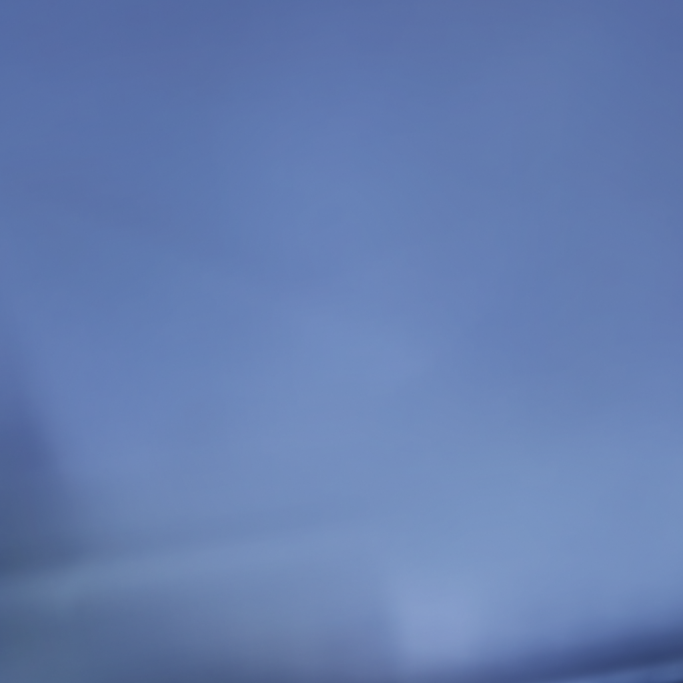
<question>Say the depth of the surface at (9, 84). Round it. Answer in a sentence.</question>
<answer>Measured from the camera, the surface at (9, 84) is 51 cm away.</answer>
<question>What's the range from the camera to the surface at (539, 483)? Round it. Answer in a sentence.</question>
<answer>The distance from the camera to the surface at (539, 483) is 69 cm.</answer>
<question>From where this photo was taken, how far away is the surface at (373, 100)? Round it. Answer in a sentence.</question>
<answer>The photo places the surface at (373, 100) at a depth of 55 cm.</answer>
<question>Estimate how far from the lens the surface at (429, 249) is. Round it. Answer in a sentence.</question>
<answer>The range from the camera to the surface at (429, 249) is 59 cm.</answer>
